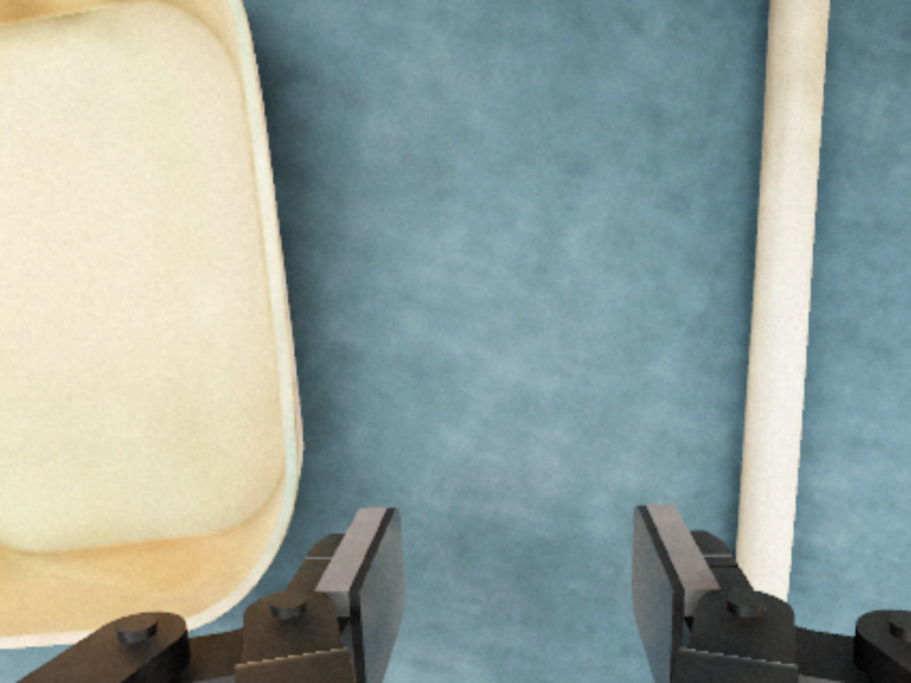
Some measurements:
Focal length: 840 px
Question: Which way should I jog the tool to line it up with the wooden drumstick located at (775, 255), left or right?
Answer: right

Question: Can you tell how far the wooden drumstick located at (775, 255) is from the camera (mm)? Number only.
Answer: 227

Question: Relative to the gripper, where exactly is the spot at pixel (90, 173): left/right, above/below, ahead/behind (mm)?
Answer: left: 115; up: 70; forward: 90

Question: Please give the three-axis offset from the jaws to the spot at pixel (656, 120). [mm]
Answer: right: 38; up: 85; forward: 115

